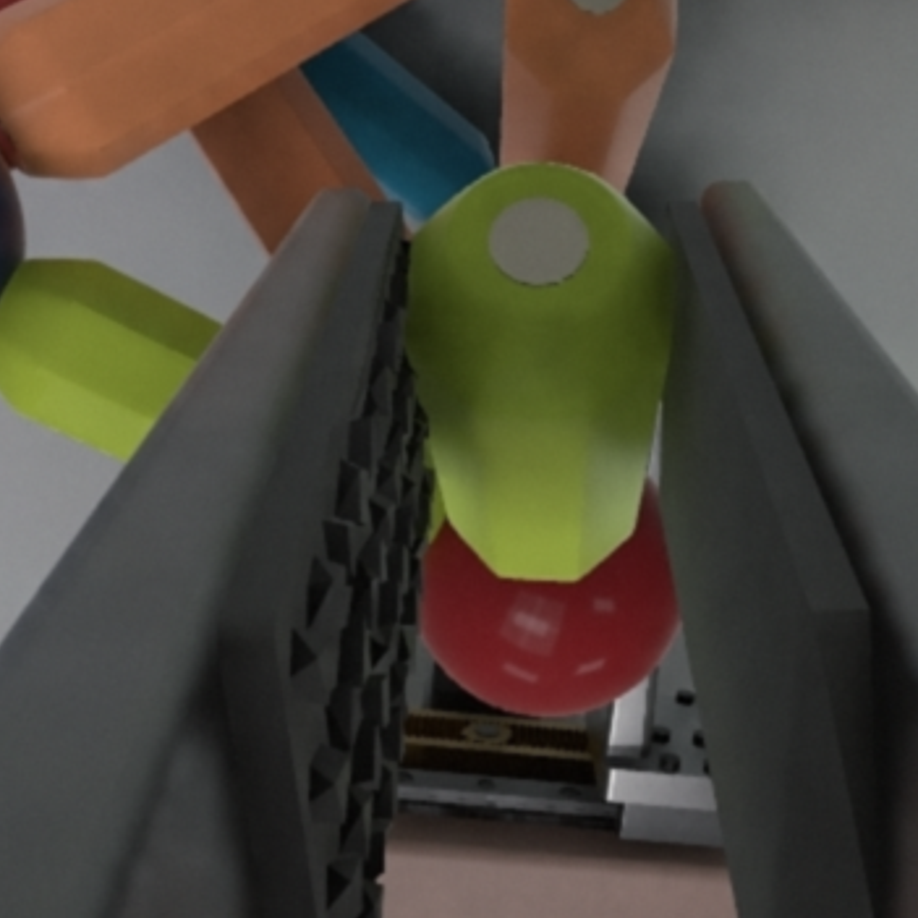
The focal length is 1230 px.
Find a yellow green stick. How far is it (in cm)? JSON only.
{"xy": [550, 362], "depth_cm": 7.3}
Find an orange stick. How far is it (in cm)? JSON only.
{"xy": [192, 24], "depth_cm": 12.5}
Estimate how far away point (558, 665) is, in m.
0.13
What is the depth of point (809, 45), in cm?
20.8
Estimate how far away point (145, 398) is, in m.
0.12
